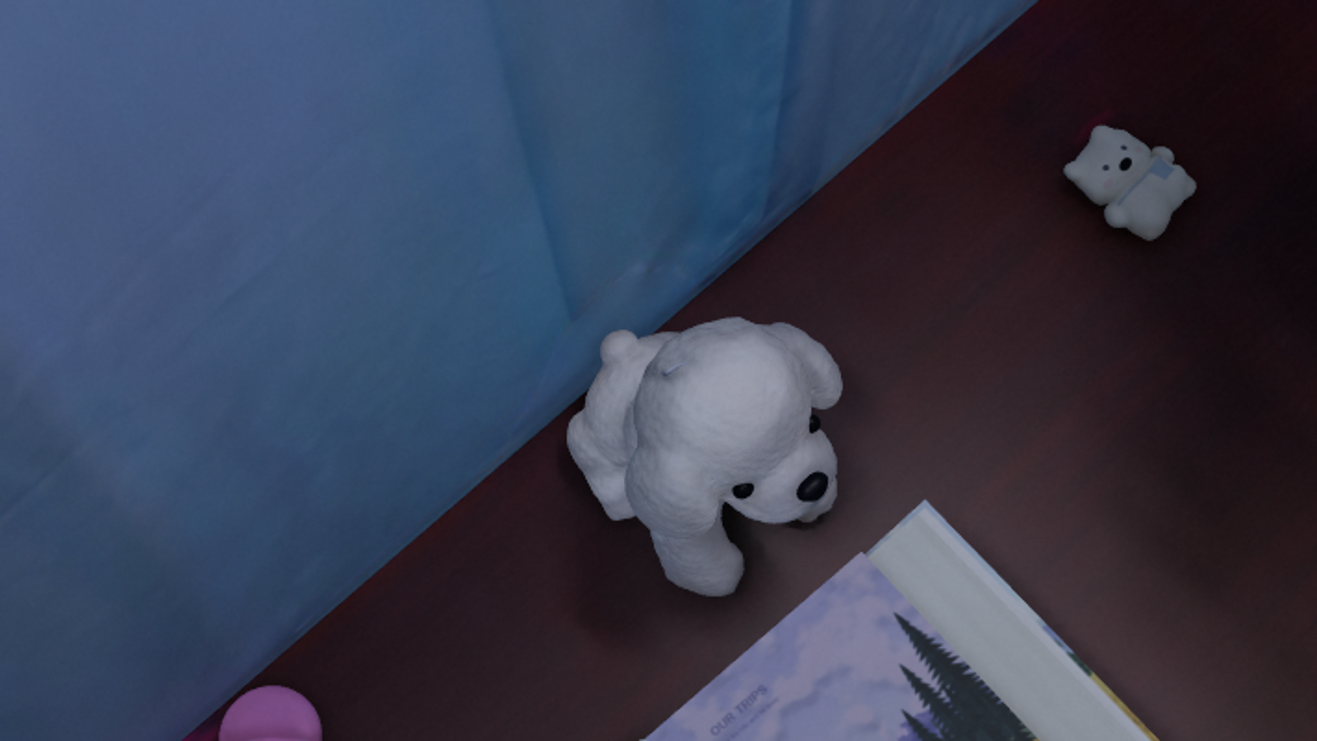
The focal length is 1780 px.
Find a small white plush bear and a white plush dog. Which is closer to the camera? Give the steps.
Small white plush bear: pixel (1149, 182), depth ≈ 109.1 cm
White plush dog: pixel (736, 427), depth ≈ 89.2 cm
Comparison: 89.2 < 109.1
Answer: white plush dog
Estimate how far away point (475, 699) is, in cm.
105.7
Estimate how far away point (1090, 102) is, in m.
1.136
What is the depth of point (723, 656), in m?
1.053
